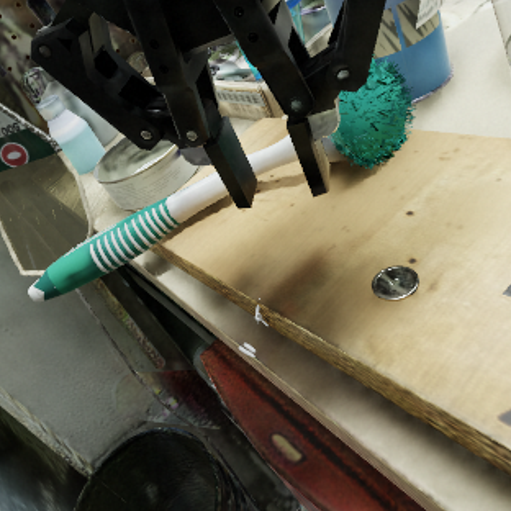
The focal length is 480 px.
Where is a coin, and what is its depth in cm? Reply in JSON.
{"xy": [388, 287], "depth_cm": 18.9}
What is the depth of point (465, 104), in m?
0.298
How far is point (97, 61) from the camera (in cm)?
19.8
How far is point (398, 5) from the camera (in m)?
0.288
